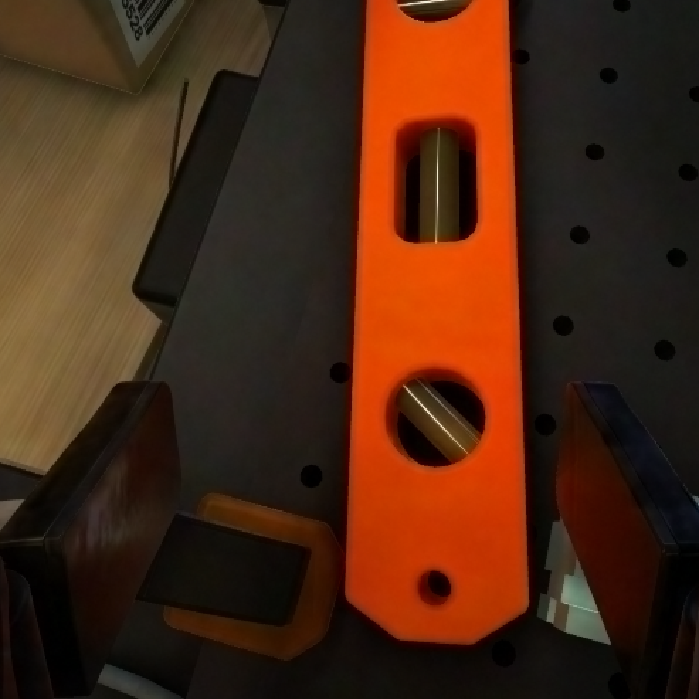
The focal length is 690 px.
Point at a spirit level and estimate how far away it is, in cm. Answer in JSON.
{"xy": [441, 31], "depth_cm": 17.2}
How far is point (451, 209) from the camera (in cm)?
16.4
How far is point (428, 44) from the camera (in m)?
0.172
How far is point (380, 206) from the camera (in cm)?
16.1
